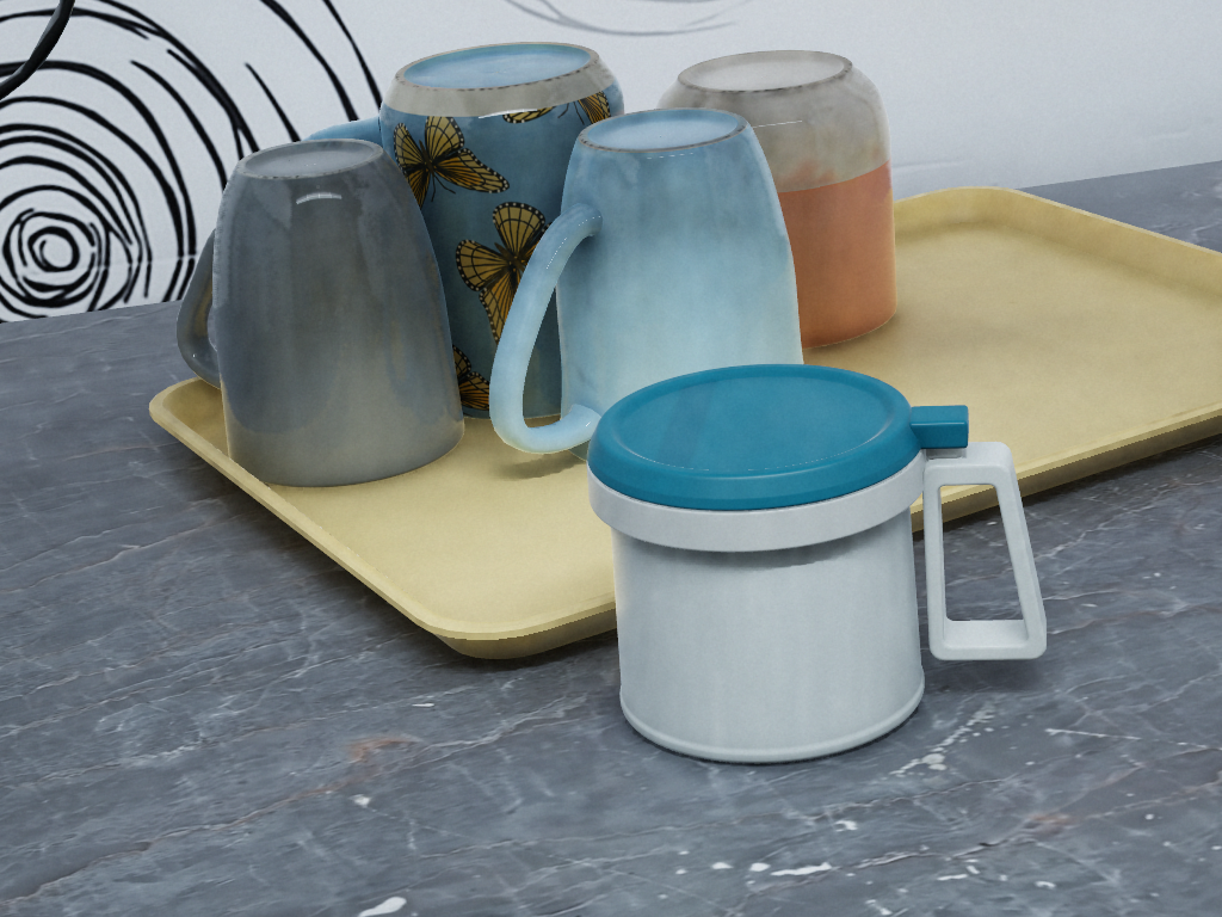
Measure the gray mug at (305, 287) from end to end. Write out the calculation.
True size ≈ 11.8 cm
Edges: (284, 144), (336, 486)
Size in the image = √((336 - 284)² + (486 - 144)²) = 346 px
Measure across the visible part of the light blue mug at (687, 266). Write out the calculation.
True size ≈ 9.6 cm
Edges: (509, 311), (789, 241)
Size in the image = √((789 - 509)² + (311 - 241)²) = 289 px
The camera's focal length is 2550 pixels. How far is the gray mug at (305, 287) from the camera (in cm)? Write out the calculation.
Distance from the camera = focal length × true size / size in the image = 2550 × 11.8 / 346 = 87.0 cm
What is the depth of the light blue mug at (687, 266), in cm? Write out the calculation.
Distance from the camera = focal length × true size / size in the image = 2550 × 9.6 / 289 = 84.7 cm
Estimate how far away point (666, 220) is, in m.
0.81
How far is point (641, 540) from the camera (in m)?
0.64
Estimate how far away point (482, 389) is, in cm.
88.7
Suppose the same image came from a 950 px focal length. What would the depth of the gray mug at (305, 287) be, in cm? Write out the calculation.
Distance from the camera = focal length × true size / size in the image = 950 × 11.8 / 346 = 32.4 cm
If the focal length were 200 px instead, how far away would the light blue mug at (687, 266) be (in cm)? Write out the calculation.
Distance from the camera = focal length × true size / size in the image = 200 × 9.6 / 289 = 6.6 cm
